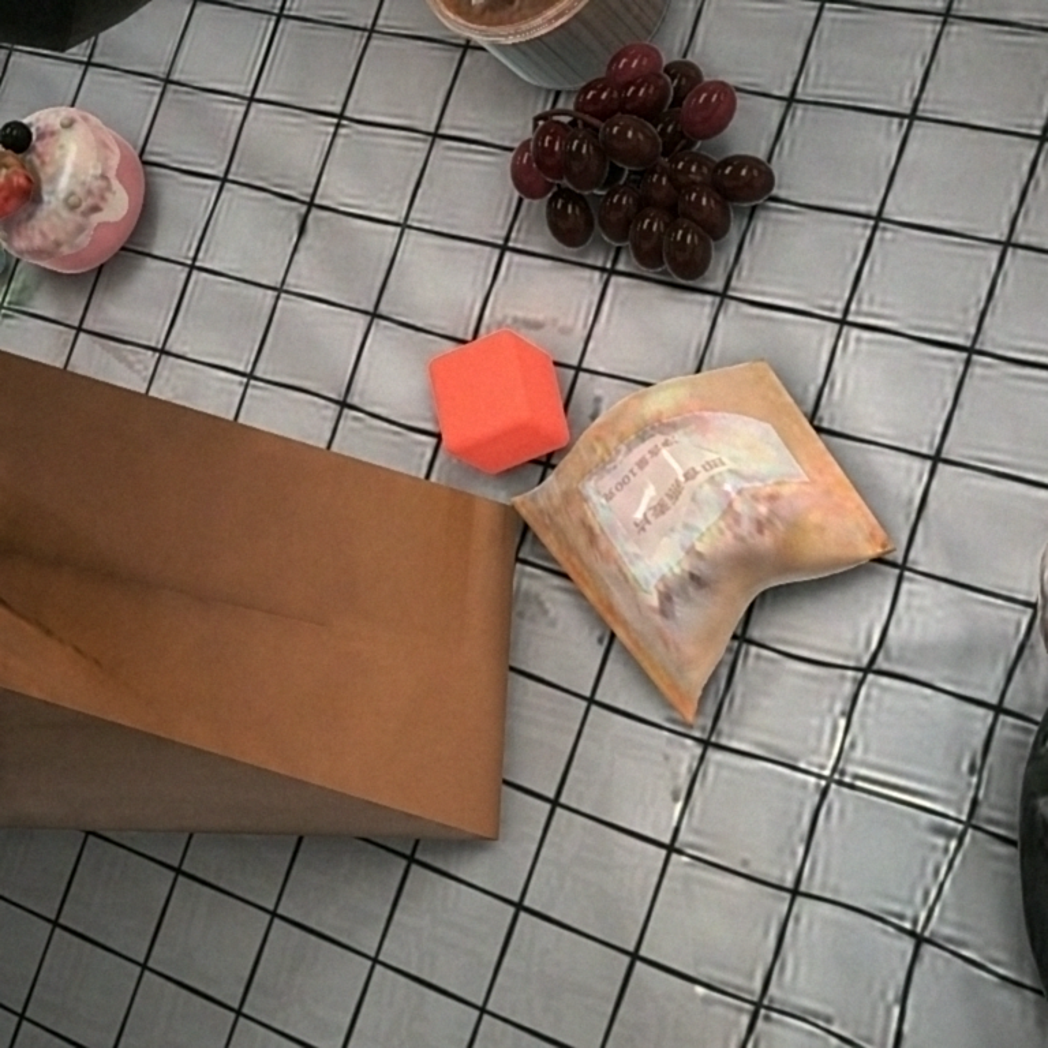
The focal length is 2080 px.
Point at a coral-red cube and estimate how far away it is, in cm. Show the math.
Location: (489, 385)
Endpoints: (483, 337), (512, 466)
Size in pixels = sqrt((512 - 483)^2 + (466 - 337)^2) = 132 px
Physical size: about 5.1 cm
Distance from the camera = focal length * physical size / size in pixels = 2080 * 5.1 / 132 = 80.4 cm
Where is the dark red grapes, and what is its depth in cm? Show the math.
Location: (661, 119)
Endpoints: (575, 249), (713, 79)
Size in pixels = sqrt((713 - 575)^2 + (249 - 79)^2) = 219 px
Physical size: about 8.2 cm
Distance from the camera = focal length * physical size / size in pixels = 2080 * 8.2 / 219 = 77.9 cm
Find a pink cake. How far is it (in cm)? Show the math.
Location: (63, 175)
Endpoints: (72, 108), (72, 272)
Size in pixels = 272 - 108 = 164 px
Physical size: about 6.9 cm
Distance from the camera = focal length * physical size / size in pixels = 2080 * 6.9 / 164 = 87.5 cm
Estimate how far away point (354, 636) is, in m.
0.68
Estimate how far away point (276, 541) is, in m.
0.65
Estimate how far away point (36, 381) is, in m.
0.54
